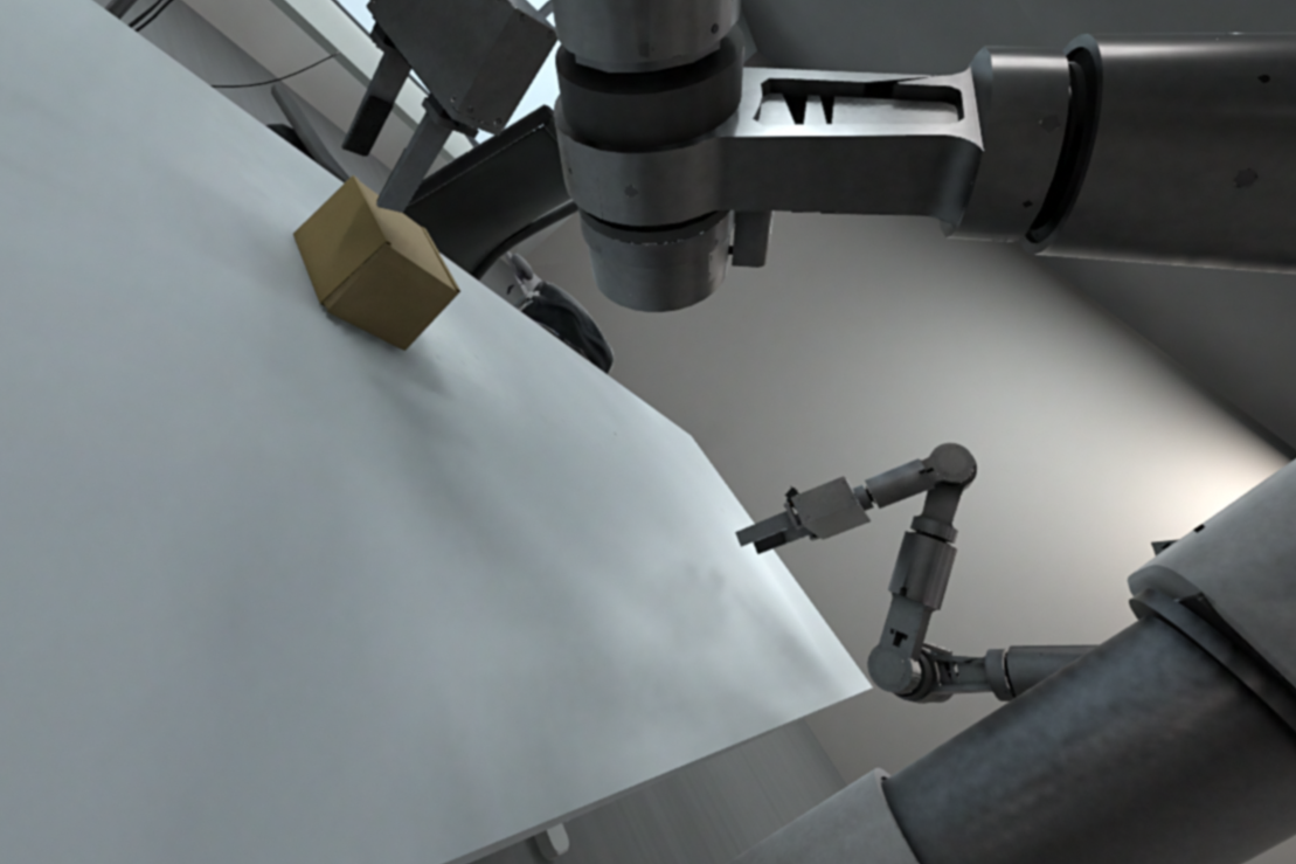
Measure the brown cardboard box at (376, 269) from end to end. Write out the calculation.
Real size ≈ 14.7 cm
Opposite edges: (314, 211), (432, 322)
Apparent size = √((432 − 314)² + (322 − 211)²) = 162 px
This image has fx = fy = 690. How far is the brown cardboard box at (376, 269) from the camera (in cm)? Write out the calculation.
Depth = focal length × real size / apparent size = 690 × 14.7 / 162 = 62.6 cm
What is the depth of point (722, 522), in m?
1.457
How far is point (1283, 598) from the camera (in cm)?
41.7
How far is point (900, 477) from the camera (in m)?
1.021
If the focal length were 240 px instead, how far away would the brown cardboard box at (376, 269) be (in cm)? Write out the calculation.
Depth = focal length × real size / apparent size = 240 × 14.7 / 162 = 21.8 cm
